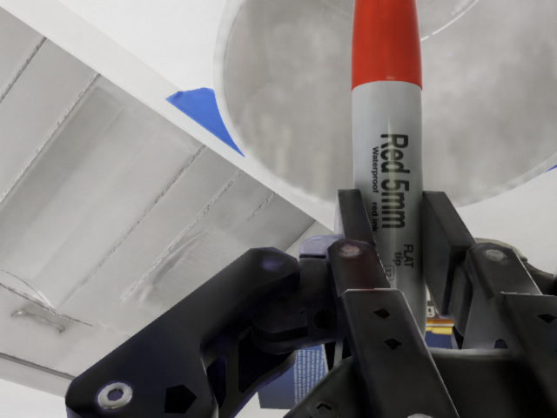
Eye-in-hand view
In camera coordinates, the spot at pixel (494, 63) has a depth of 22.0 cm.
The distance from the spot at pixel (372, 410) to the spot at pixel (15, 231) is 41.5 cm.
The spot at pixel (15, 231) has a depth from the camera of 43.3 cm.
In the real scene, the spot at pixel (461, 261) and the spot at pixel (9, 306) are separated by 117.3 cm, point to point.
Of the spot at pixel (461, 247) and the spot at pixel (163, 155), the shallower in depth is the spot at pixel (461, 247).
